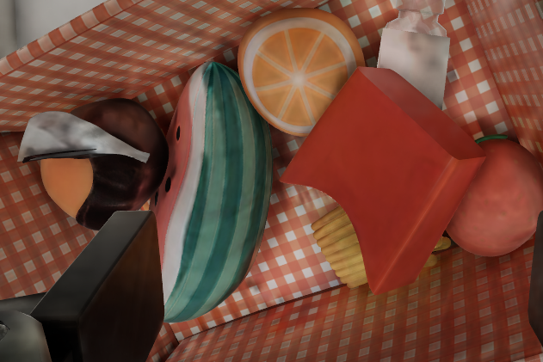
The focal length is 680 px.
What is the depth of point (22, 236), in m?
0.32
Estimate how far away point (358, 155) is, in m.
0.28
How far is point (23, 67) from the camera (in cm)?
26.3
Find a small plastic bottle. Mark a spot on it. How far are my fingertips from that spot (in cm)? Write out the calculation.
Where the fingertips would meet: at (346, 250), depth ≈ 12.2 cm
Small plastic bottle: at (419, 30), depth ≈ 29.0 cm
Ahead = object depth - fingertip depth = 29.0 - 12.2 = 16.8 cm
Right of the fingertips ≈ 3.5 cm
Down from the fingertips ≈ -7.6 cm
Straight-line distance = sqrt(ahead^2 + right^2 + down^2) = sqrt(16.8^2 + 3.5^2 + (-7.6)^2) = 18.8 cm
